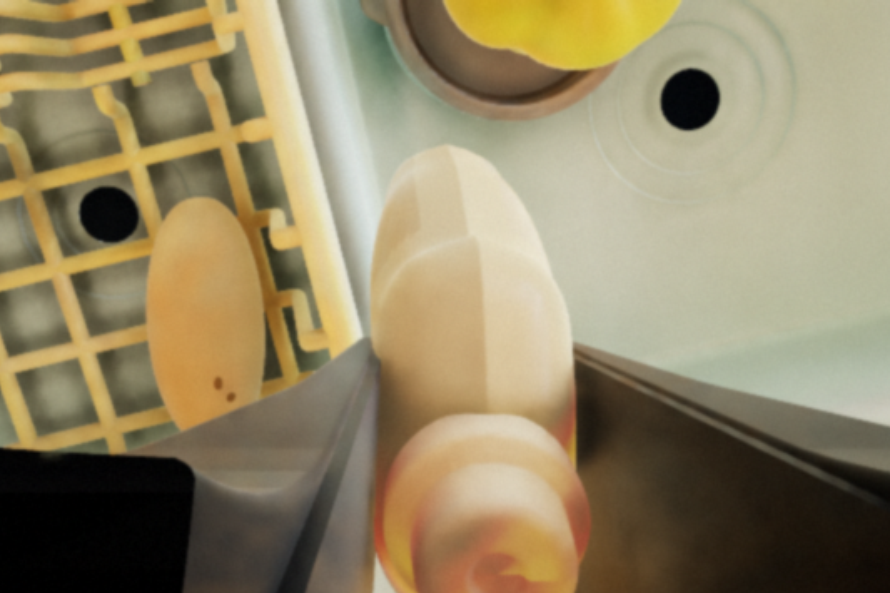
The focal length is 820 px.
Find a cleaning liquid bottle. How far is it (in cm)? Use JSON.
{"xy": [468, 525], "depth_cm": 6.7}
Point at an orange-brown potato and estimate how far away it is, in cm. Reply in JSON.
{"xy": [184, 324], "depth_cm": 20.6}
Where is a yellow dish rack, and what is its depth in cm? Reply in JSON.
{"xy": [283, 81], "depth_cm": 17.1}
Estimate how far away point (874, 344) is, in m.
0.24
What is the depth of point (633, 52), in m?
0.24
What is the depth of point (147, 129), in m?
0.23
